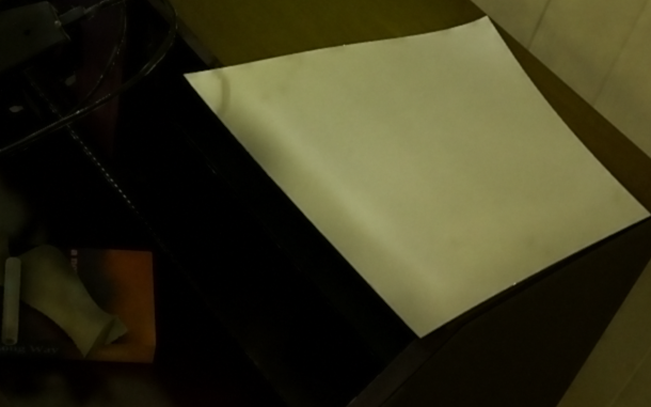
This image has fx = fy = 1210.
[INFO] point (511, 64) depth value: 109.8 centimeters.
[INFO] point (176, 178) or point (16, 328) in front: Point (16, 328).
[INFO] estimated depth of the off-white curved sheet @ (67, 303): 107.4 centimeters.
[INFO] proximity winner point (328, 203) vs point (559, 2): Point (328, 203).
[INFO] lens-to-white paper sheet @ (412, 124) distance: 102.3 centimeters.
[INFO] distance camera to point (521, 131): 104.6 centimeters.
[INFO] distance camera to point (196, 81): 100.5 centimeters.
